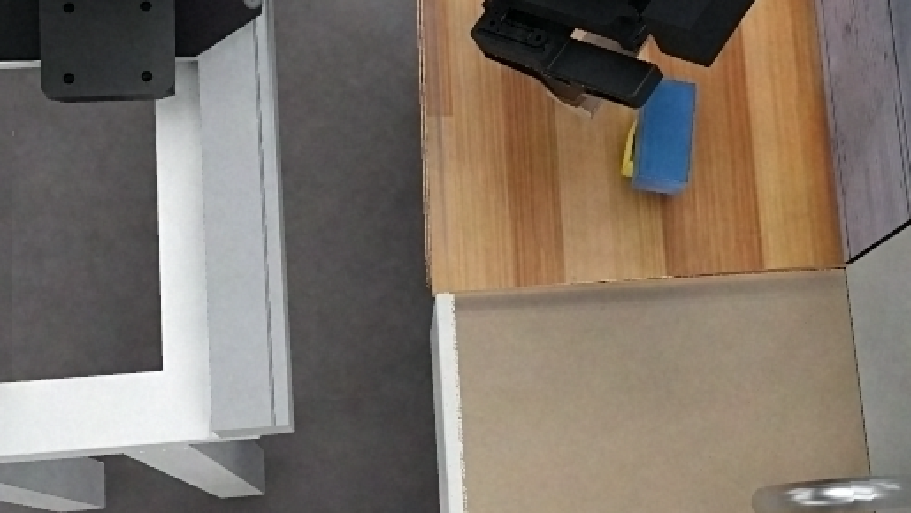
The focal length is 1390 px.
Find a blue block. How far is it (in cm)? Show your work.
Position in the image: (674, 105)
Edge pixels: (658, 192), (669, 79)
Size in the image = sqrt((669 - 658)**2 + (192 - 79)**2) = 114 px
Real size ~ 6.3 cm
Distance from the camera = focal length * real size / size in the image = 1390 * 6.3 / 114 = 76.8 cm
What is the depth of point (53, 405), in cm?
76.3
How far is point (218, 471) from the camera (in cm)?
98.2
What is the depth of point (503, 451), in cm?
77.0
